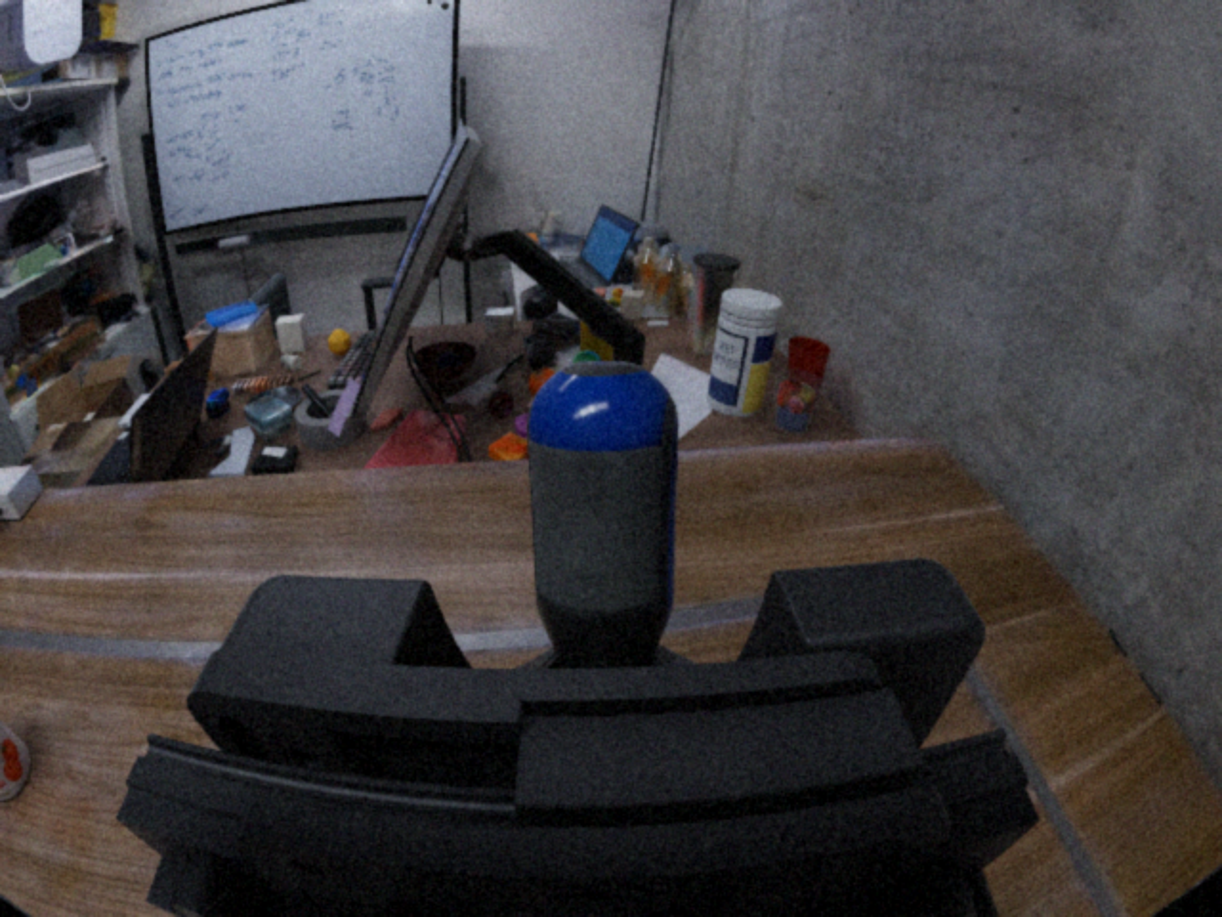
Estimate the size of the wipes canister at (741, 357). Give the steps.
Real size ~ 22.7 cm
Opposite edges: (731, 416), (753, 290)
Size in pixels = sqrt((753 - 731)**2 + (416 - 290)**2) = 128 px
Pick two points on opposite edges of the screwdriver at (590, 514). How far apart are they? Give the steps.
Real size ~ 3.1 cm
Opposite edges: (533, 514), (675, 514)
Size in pixels = 675 - 533 = 142 px
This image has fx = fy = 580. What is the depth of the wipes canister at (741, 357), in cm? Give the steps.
Distance = focal length * real size / size in pixels = 580 * 22.7 / 128 = 102.9 cm
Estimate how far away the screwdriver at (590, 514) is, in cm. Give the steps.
Distance = focal length * real size / size in pixels = 580 * 3.1 / 142 = 12.7 cm
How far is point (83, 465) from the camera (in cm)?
79.1
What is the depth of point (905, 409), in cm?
85.8
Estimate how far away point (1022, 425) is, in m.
0.609
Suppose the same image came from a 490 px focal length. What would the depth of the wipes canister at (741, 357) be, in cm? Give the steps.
Distance = focal length * real size / size in pixels = 490 * 22.7 / 128 = 86.9 cm
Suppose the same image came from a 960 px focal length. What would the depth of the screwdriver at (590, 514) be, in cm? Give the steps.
Distance = focal length * real size / size in pixels = 960 * 3.1 / 142 = 21.0 cm
